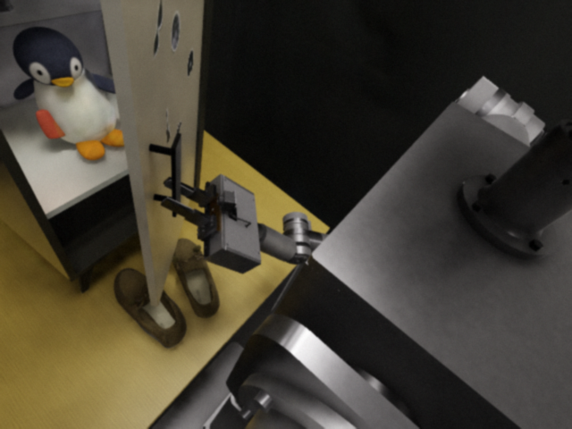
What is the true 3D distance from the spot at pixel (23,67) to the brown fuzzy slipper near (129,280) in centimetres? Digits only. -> 49.5
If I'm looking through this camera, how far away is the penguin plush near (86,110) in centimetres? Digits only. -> 60.6
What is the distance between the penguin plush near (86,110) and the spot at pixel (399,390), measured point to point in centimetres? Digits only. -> 68.1
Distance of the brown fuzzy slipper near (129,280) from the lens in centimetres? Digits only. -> 80.5
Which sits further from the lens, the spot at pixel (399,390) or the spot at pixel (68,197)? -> spot at pixel (68,197)
